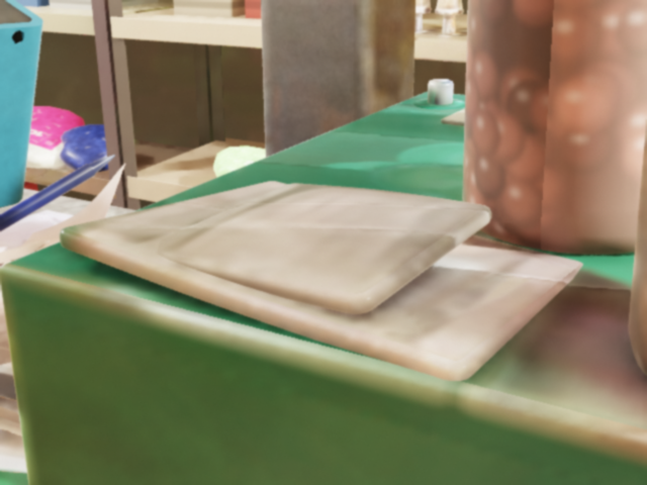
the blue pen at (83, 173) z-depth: 51.3 centimetres
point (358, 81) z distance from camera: 88.1 centimetres
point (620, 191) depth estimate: 30.8 centimetres
